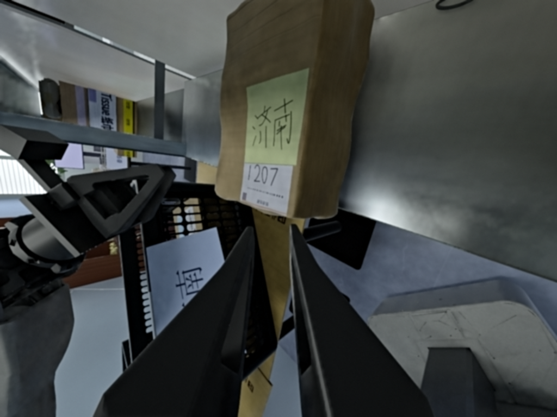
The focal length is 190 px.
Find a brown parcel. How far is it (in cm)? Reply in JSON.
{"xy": [278, 166], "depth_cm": 17.9}
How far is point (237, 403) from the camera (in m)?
0.080
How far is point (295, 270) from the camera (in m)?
0.079
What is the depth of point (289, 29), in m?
0.157
